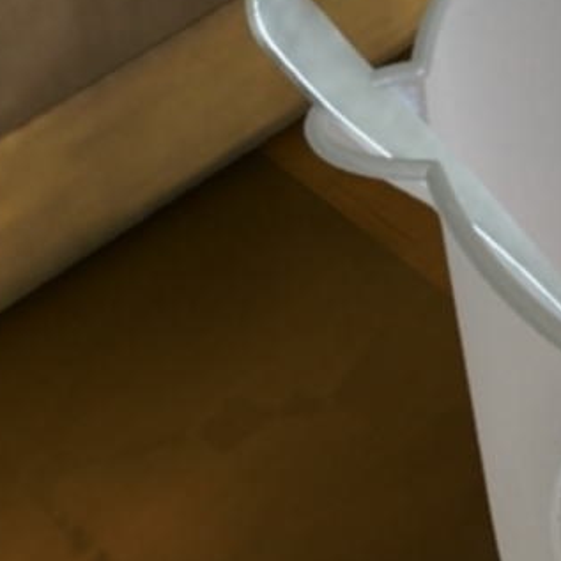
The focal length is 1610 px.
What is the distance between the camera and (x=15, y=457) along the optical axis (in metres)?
0.343

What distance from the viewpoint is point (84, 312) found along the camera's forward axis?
1.208ft

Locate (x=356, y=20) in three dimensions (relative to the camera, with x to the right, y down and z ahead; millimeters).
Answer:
(19, -64, 398)

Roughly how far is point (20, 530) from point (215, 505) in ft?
0.131

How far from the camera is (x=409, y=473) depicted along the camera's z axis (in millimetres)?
332

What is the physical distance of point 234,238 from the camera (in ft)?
1.245

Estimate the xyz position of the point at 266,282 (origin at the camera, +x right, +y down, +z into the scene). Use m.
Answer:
(-0.003, 0.000, 0.370)

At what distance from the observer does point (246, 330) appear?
1.183ft

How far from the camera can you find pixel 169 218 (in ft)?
1.265

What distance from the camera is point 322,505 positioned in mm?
328

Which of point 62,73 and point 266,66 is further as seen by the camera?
point 266,66

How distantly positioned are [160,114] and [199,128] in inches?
0.55

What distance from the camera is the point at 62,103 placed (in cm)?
34.9

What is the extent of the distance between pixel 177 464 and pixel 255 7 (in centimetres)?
14.2

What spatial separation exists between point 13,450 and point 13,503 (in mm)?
14

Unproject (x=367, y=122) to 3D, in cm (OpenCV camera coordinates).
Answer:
(1.2, -2.3, 23.0)

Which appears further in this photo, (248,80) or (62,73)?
(248,80)

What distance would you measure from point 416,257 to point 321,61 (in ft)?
0.485

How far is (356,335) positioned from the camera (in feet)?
1.171
